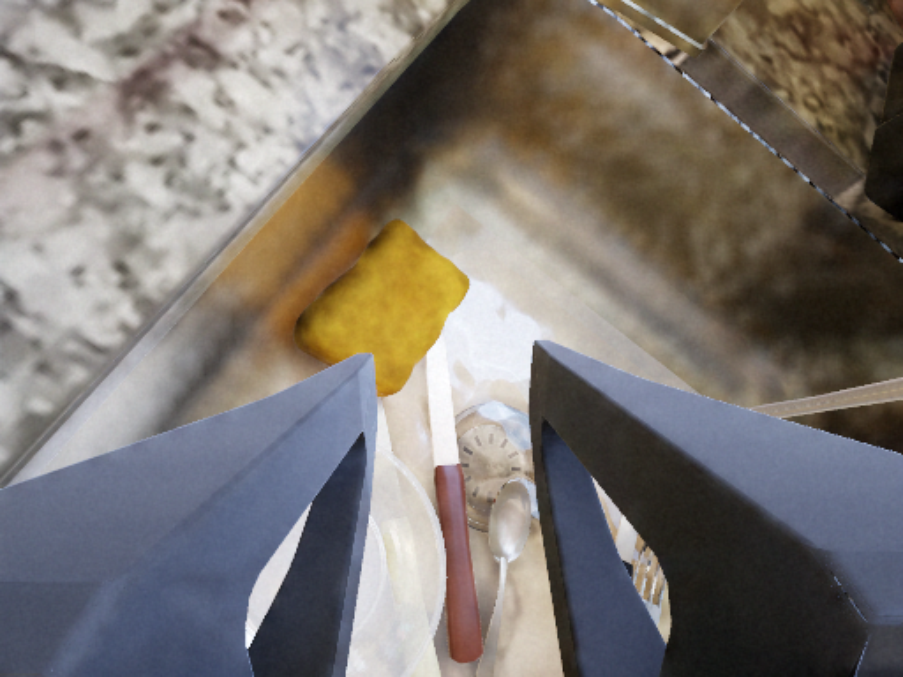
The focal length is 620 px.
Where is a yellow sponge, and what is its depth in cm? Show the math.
Pixel: (408, 319)
Opposite edges: (339, 276), (433, 344)
Apparent span = √((433 − 339)² + (344 − 276)²) = 116 px
Actual span ≈ 5.8 cm
Depth = focal length × actual span ÷ apparent span = 620 × 5.8 ÷ 116 = 31.0 cm
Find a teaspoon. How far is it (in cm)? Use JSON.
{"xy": [505, 559], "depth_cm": 32.7}
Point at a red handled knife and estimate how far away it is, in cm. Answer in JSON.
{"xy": [459, 626], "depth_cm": 30.4}
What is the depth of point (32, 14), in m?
0.17
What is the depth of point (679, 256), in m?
0.38
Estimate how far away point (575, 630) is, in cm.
7.6
